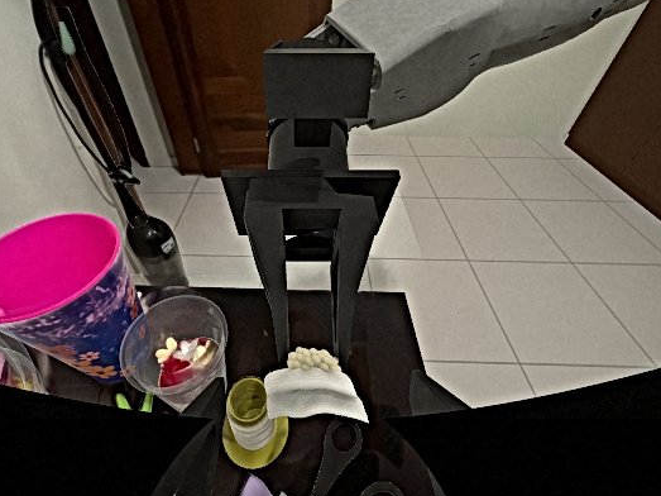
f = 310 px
The z-distance from the camera to the point at (262, 465) is 10.5 inches.
From the viewpoint of this photo, the white pearl trimmed bow near (321, 372) is 5.1 inches away.
The direct distance between the point at (298, 194) and the white pearl trimmed bow near (321, 372) works out to 3.5 inches.
Measured from the camera, the point at (71, 304) is 7.4 inches away.
The estimated depth of the point at (65, 292) from the camera is 10.4 inches.
